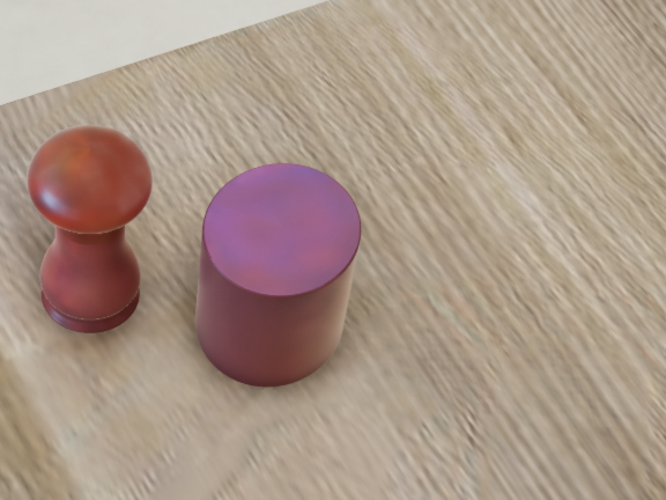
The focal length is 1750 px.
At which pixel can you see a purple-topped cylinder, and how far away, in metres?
[269,266], 0.409 metres

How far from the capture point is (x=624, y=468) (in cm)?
43.2

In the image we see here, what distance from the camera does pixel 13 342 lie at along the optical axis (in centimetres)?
43.5

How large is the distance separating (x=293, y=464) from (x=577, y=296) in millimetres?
93

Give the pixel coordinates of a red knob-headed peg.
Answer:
(75, 192)

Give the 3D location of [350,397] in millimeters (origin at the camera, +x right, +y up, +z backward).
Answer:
(4, -37, -436)

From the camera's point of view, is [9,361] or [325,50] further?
[325,50]

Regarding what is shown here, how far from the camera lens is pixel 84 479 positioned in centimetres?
41.5

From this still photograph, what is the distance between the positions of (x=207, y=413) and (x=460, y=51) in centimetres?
14.5

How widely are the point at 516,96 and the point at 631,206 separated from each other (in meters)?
0.048

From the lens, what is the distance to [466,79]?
19.90 inches

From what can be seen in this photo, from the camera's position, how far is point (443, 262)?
465mm

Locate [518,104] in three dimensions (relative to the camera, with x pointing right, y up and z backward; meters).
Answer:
(0.053, 0.042, -0.502)

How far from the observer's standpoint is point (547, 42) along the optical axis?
518 millimetres

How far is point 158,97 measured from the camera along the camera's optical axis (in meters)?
0.489

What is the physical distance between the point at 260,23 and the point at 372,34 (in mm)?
33

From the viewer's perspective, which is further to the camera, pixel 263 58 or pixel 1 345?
pixel 263 58

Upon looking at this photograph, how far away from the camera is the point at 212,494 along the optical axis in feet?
1.364

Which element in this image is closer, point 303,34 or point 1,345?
point 1,345
